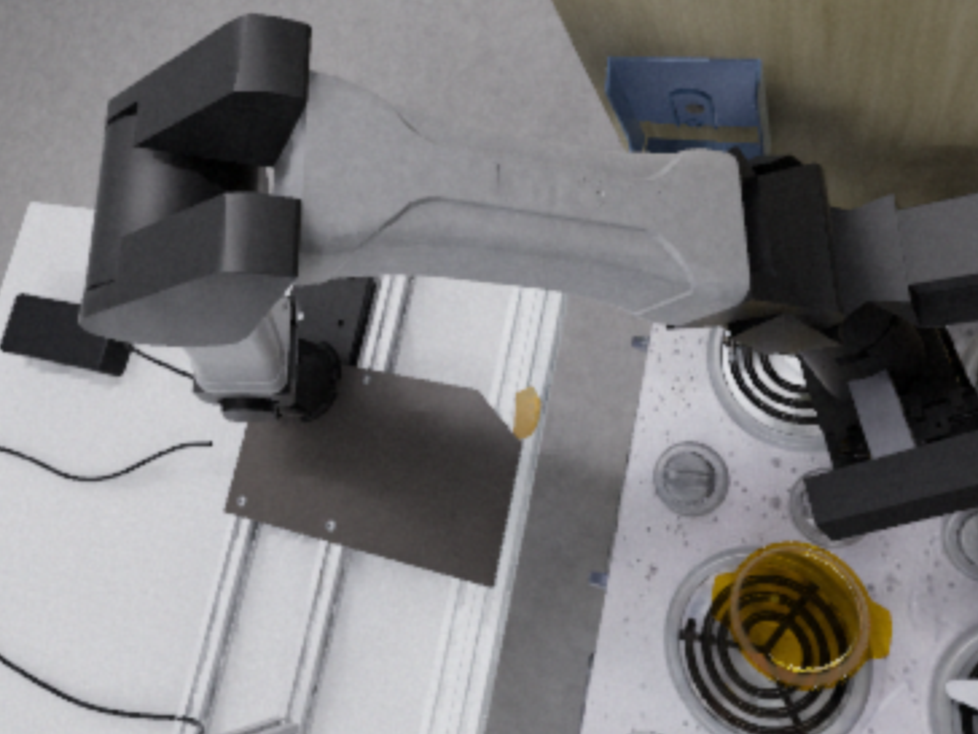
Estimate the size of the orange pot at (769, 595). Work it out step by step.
Actual span ≈ 8.7 cm
Edge pixels: (746, 658), (857, 573)
Span in pixels = √((857 - 746)² + (658 - 573)²) = 140 px
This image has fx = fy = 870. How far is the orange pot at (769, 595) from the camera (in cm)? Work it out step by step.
Depth = focal length × actual span / span in pixels = 870 × 8.7 / 140 = 54.1 cm
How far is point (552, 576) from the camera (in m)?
1.246
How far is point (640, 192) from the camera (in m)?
0.332
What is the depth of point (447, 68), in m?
1.555
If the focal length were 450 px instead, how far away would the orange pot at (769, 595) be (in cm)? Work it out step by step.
Depth = focal length × actual span / span in pixels = 450 × 8.7 / 140 = 28.0 cm
